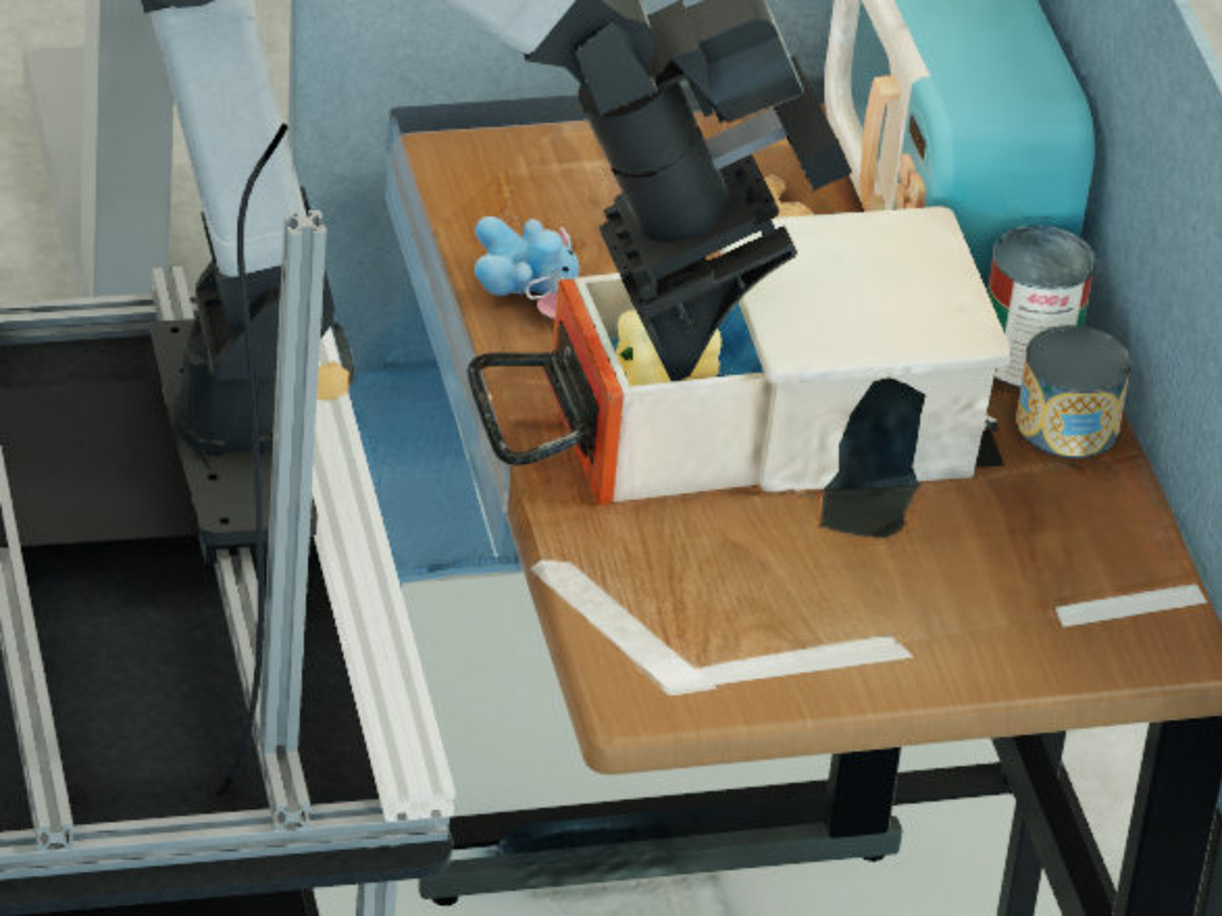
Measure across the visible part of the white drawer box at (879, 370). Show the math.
Actual size ~ 20.4 cm
Endpoints: (863, 212), (897, 531)
Size in pixels = sqrt((897 - 863)**2 + (531 - 212)**2) = 321 px
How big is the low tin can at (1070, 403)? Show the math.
Actual size ~ 8.3 cm
Endpoints: (1062, 457), (1083, 326)
Size in pixels = sqrt((1083 - 1062)**2 + (457 - 326)**2) = 133 px
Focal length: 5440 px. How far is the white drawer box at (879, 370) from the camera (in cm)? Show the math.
Depth = focal length * actual size / size in pixels = 5440 * 20.4 / 321 = 345.7 cm
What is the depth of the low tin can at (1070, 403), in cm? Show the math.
Depth = focal length * actual size / size in pixels = 5440 * 8.3 / 133 = 339.5 cm
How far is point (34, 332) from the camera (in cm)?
335.0
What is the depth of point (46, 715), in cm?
303.7
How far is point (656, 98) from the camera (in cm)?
310.4
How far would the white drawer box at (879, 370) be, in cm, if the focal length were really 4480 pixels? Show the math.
Depth = focal length * actual size / size in pixels = 4480 * 20.4 / 321 = 284.7 cm
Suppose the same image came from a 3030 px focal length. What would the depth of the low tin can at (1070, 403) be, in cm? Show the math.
Depth = focal length * actual size / size in pixels = 3030 * 8.3 / 133 = 189.1 cm
